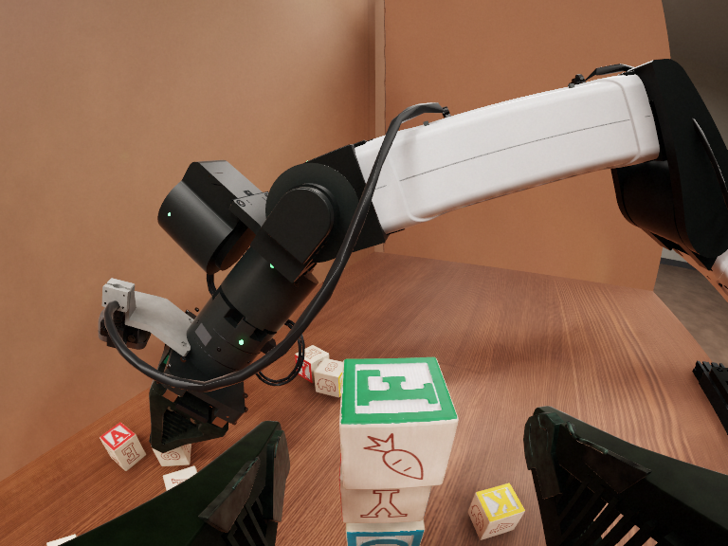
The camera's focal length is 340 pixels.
Query: How big is the depth gap between the spot at pixel column 458, row 123 and the green topped letter block at column 383, row 434?
Result: 8.9 centimetres
Query: How far does the spot at pixel column 609, row 258 lie from the point of view of this shot?
Result: 67.7 centimetres
Query: Let me know the depth of the spot at pixel column 394, row 428.
Result: 7.6 centimetres
Query: Guess how far the yellow topped block at column 492, row 517 is from the lens.
Result: 18.0 centimetres
Query: depth from camera for the spot at pixel column 240, row 430
Result: 30.2 centimetres
Query: Between the spot at pixel column 223, row 254 and the spot at pixel column 181, row 277, how much farther out is the latter?
Result: 16.3 centimetres
Query: What distance is the spot at pixel column 89, row 486 from the camera at?
Result: 19.2 centimetres
